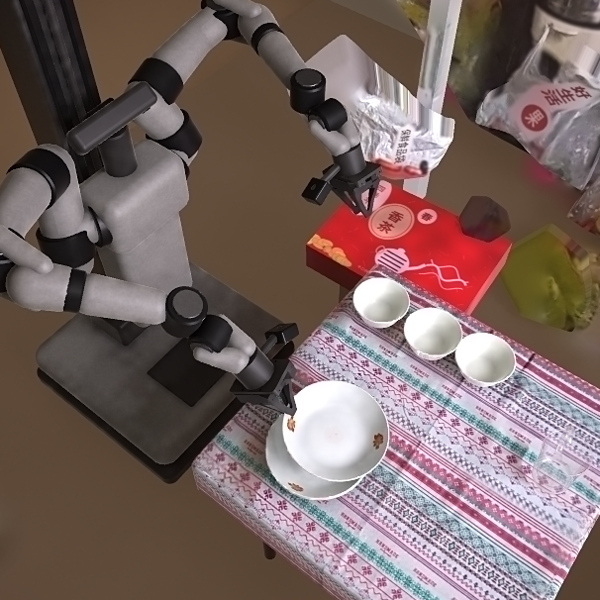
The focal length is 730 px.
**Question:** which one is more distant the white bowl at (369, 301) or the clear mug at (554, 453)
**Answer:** the white bowl

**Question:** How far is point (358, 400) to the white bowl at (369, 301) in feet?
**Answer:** 0.8 ft

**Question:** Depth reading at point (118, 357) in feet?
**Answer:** 5.9 ft

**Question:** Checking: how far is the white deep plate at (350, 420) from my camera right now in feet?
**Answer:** 4.1 ft

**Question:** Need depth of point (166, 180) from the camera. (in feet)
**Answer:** 4.5 ft

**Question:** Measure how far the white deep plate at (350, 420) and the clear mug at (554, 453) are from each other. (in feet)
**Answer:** 1.1 ft

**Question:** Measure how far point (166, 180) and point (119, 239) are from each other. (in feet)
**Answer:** 0.5 ft

